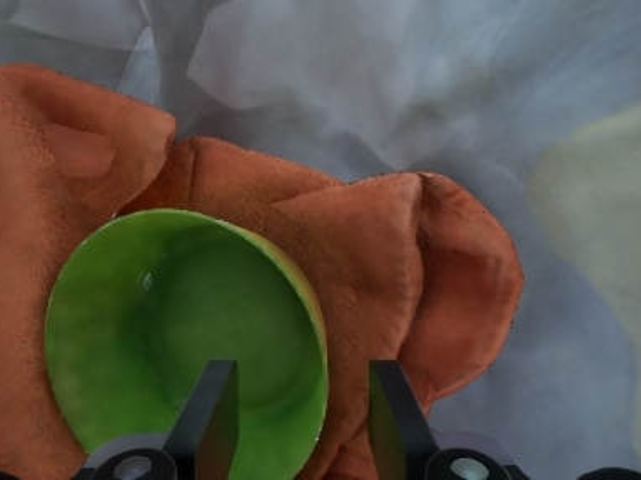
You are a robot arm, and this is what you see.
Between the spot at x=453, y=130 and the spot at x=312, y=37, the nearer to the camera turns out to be the spot at x=453, y=130.
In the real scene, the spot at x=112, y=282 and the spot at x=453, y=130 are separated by 16.2 cm, point to point.
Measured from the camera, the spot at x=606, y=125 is 14.2 cm away.
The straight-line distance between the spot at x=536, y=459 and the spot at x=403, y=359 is 9.0 cm.
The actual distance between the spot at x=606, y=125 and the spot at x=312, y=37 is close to 14.6 cm.
